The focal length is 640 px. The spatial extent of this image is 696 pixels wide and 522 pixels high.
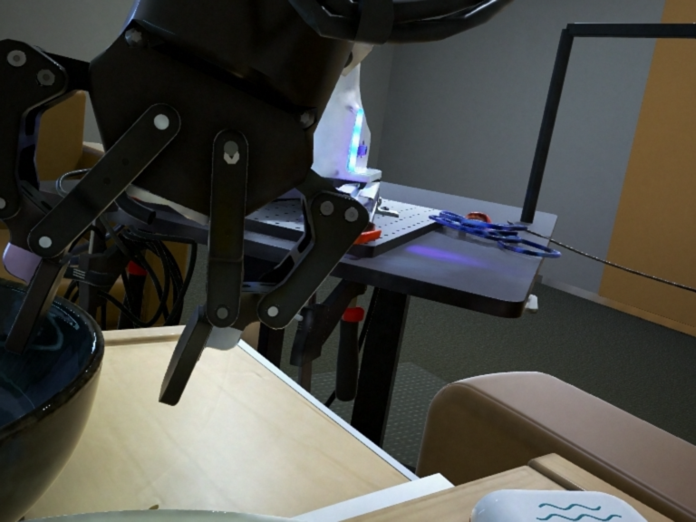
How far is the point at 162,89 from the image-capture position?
8.55 inches

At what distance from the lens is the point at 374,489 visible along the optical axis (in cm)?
30.1

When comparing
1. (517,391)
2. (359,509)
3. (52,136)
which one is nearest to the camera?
(359,509)

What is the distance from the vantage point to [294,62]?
0.204m

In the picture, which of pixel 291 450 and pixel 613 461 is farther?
pixel 613 461

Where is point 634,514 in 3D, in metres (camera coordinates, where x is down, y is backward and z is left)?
(0.081, -0.203, -0.091)

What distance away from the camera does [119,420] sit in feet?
1.085

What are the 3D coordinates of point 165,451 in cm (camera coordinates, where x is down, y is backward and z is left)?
(9.2, -30.7, 8.8)

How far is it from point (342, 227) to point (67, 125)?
1.855 metres

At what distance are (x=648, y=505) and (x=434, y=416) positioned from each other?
15.8 centimetres

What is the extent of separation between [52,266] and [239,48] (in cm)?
10.2

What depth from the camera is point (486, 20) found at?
165 millimetres

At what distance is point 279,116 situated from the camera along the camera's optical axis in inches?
8.94

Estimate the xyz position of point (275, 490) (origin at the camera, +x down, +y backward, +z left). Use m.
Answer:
(0.104, -0.288, 0.033)

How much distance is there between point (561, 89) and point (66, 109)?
1.390m

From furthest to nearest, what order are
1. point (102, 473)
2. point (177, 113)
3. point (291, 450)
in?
point (291, 450)
point (102, 473)
point (177, 113)

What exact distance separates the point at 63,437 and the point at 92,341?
0.162 ft

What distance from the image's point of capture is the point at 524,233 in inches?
41.32

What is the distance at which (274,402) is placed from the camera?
1.241ft

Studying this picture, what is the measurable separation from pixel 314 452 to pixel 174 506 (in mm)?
83

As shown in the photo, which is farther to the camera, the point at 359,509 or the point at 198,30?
the point at 359,509

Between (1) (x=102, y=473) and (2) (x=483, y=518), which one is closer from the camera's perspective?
(2) (x=483, y=518)

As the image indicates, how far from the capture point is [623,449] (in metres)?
0.378
